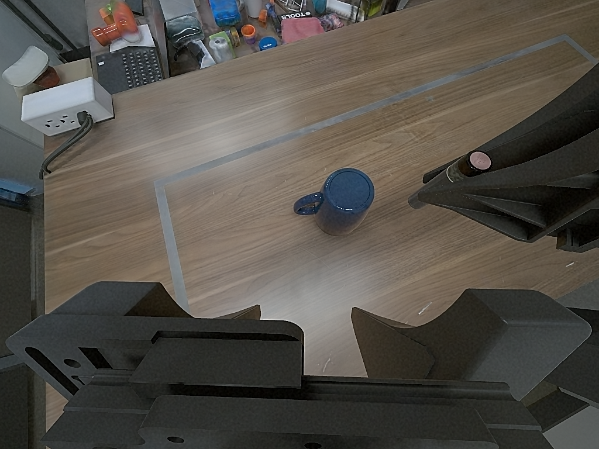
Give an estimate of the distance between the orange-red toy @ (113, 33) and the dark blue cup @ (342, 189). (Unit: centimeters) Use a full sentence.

Going straight from the orange-red toy @ (113, 33) to the dark blue cup @ (342, 189) covers 96 cm.

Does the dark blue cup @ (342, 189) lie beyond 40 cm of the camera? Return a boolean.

false

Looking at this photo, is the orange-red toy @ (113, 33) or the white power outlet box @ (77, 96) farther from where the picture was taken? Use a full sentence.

Ranking the orange-red toy @ (113, 33) and the white power outlet box @ (77, 96) by depth, the farther comes out as the orange-red toy.

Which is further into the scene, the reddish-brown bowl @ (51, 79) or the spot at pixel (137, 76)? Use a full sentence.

In this photo, of the reddish-brown bowl @ (51, 79) and the spot at pixel (137, 76), the more distant one is the reddish-brown bowl @ (51, 79).

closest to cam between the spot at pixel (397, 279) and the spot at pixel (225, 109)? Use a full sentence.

In the comparison between the spot at pixel (397, 279) and the spot at pixel (225, 109), the closer to the camera is the spot at pixel (397, 279).

